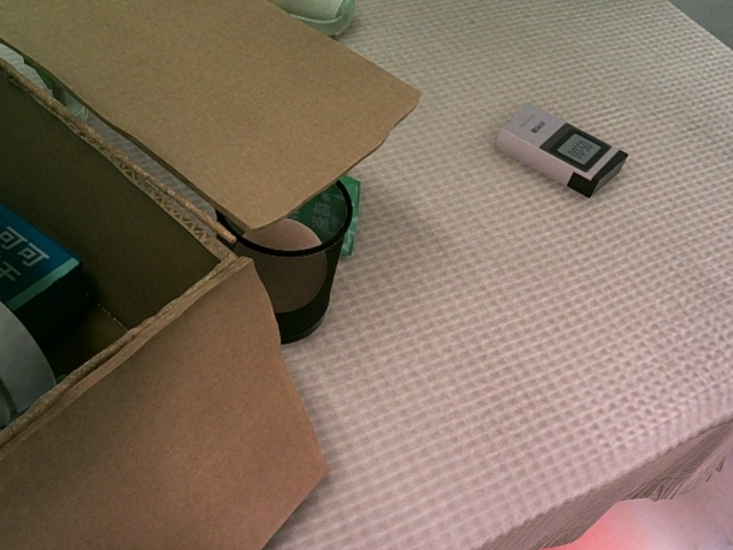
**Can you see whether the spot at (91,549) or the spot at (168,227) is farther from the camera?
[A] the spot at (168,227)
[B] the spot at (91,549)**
[A]

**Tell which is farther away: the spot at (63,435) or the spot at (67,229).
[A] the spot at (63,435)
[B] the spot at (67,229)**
[B]

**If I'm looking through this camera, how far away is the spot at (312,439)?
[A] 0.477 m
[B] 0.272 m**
[A]

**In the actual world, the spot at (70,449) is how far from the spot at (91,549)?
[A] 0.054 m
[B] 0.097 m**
[A]

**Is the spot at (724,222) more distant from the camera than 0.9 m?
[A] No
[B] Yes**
[A]

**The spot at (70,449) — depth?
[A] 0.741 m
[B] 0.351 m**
[B]

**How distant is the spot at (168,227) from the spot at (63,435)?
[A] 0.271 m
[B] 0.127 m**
[B]

